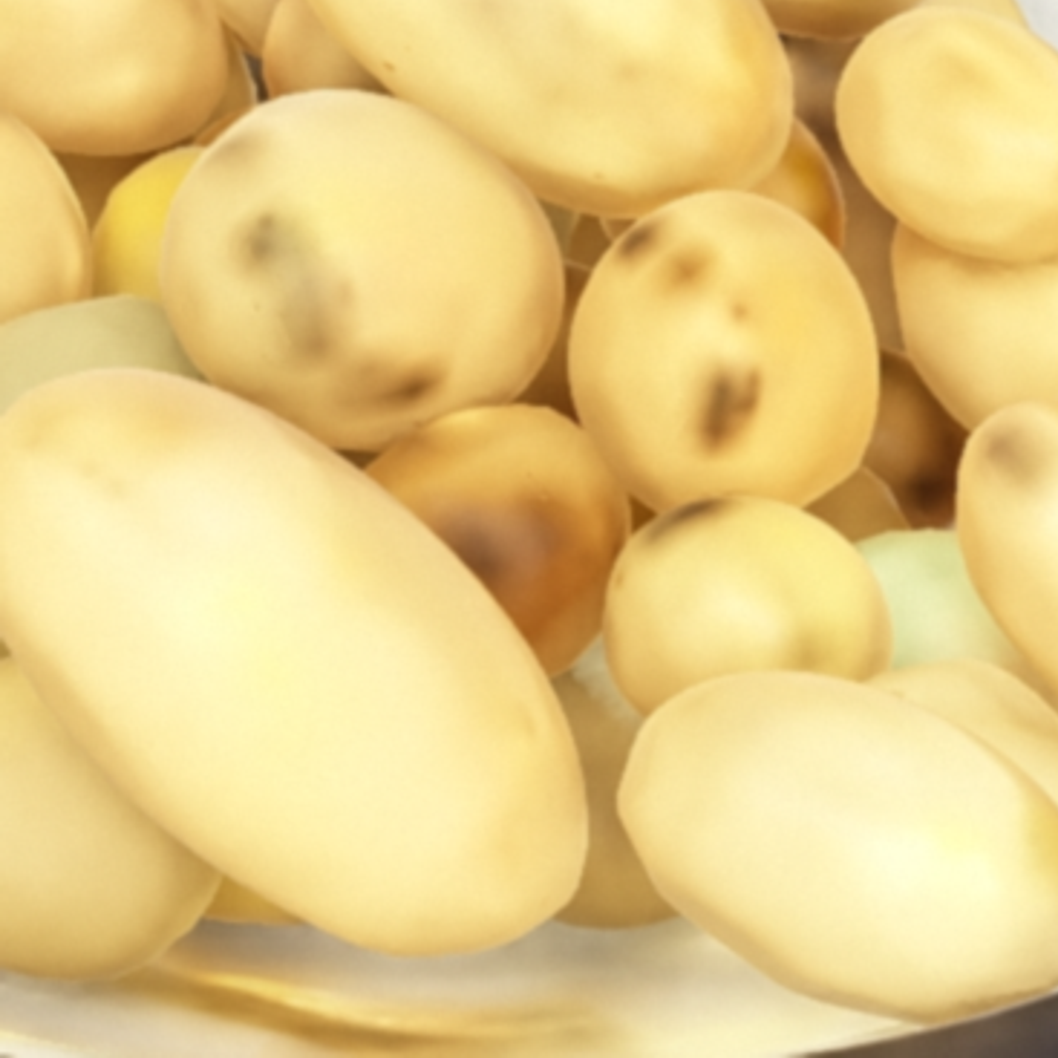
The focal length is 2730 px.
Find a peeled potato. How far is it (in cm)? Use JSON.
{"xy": [217, 583], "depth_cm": 36.0}
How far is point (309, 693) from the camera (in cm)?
36.2
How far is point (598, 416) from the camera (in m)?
0.44
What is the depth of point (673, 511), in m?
0.43
